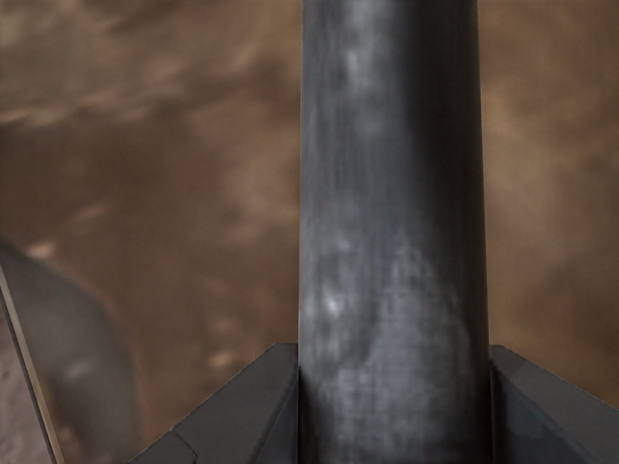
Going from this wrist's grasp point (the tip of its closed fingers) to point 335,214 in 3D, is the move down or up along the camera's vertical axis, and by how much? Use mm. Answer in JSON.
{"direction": "up", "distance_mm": 25}

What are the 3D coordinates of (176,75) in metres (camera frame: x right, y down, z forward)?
(-0.028, -0.033, 0.150)

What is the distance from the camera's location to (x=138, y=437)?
0.140 m

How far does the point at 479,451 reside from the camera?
0.088 metres

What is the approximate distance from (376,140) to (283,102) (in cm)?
6.2

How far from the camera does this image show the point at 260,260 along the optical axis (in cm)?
14.4

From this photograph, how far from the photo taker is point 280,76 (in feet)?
0.491

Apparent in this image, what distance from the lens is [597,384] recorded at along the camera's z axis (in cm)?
13.9

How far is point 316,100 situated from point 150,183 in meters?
0.061

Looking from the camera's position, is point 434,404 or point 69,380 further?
point 69,380

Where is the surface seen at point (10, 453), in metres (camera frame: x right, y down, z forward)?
(-0.171, 0.127, 0.402)

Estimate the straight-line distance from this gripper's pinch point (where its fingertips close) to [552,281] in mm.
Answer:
52

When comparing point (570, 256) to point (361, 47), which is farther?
point (570, 256)

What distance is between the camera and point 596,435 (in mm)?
74

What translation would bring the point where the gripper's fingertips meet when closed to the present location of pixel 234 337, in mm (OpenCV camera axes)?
(-25, -1, 32)

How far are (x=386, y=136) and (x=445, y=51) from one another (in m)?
0.015

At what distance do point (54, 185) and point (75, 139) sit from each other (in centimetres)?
1.1

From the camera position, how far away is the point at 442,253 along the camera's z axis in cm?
8.9

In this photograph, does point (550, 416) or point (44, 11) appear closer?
point (550, 416)

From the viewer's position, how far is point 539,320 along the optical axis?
141mm

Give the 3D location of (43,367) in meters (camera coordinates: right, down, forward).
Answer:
(-0.054, 0.028, 0.143)

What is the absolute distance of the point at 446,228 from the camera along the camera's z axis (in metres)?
0.090

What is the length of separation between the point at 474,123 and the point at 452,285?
2.3cm

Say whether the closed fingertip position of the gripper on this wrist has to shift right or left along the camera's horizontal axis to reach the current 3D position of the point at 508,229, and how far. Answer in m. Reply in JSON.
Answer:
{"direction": "right", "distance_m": 0.031}
